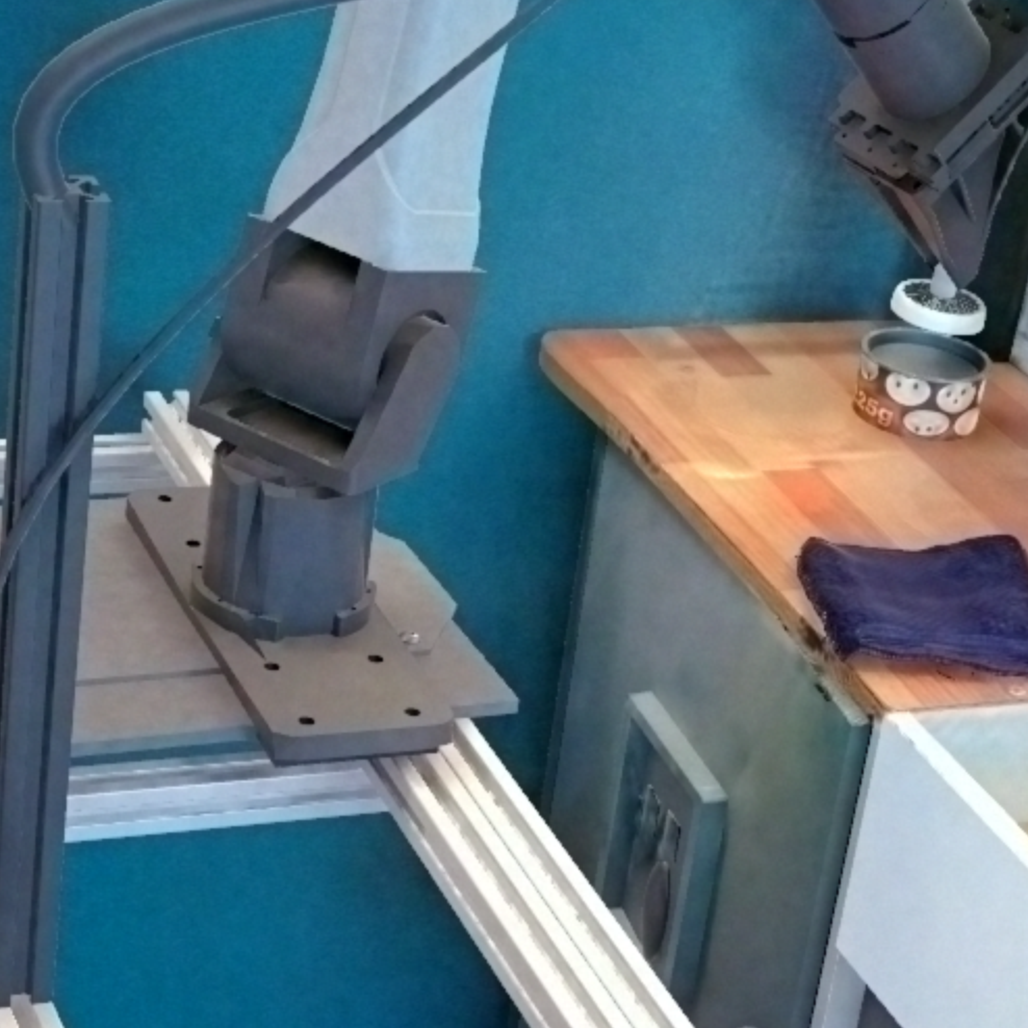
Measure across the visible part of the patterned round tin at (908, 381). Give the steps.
True size ≈ 6.2 cm
Opposite edges: (857, 369), (982, 400)
Apparent size = √((982 − 857)² + (400 − 369)²) = 129 px
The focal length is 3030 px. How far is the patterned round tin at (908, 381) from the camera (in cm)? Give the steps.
Depth = focal length × true size ÷ apparent size = 3030 × 6.2 ÷ 129 = 145.6 cm
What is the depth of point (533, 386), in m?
1.54
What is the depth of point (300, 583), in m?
1.12
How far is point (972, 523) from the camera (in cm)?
138.6
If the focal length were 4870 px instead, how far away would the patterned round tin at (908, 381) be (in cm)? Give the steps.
Depth = focal length × true size ÷ apparent size = 4870 × 6.2 ÷ 129 = 234.1 cm
